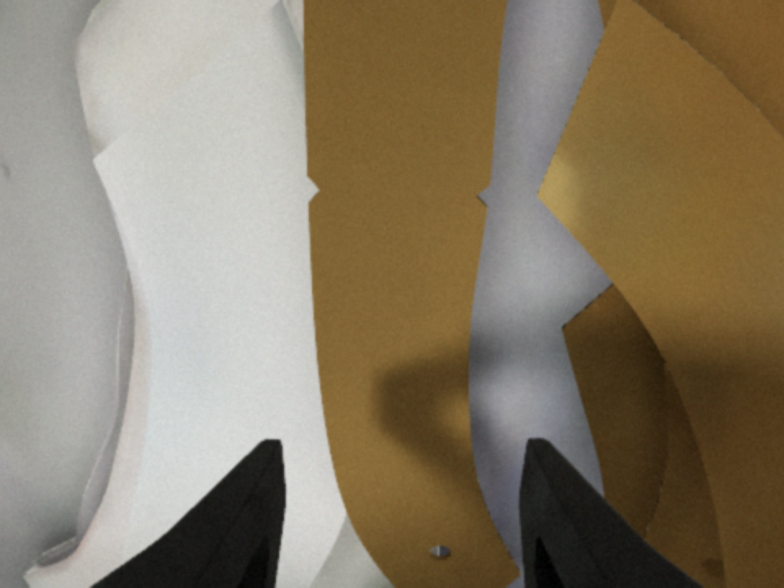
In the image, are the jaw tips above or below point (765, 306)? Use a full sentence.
The jaw tips appear below point (765, 306) in the image.
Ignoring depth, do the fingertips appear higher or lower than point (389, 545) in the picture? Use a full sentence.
In the picture, the fingertips appear higher than point (389, 545).
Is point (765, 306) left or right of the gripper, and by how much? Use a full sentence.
The sideways correction needed to align the end effector with point (765, 306) is 2.2 in to the right.
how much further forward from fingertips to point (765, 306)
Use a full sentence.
In the pointing direction, the distance still to close between the jaws and point (765, 306) is 0.5 in.
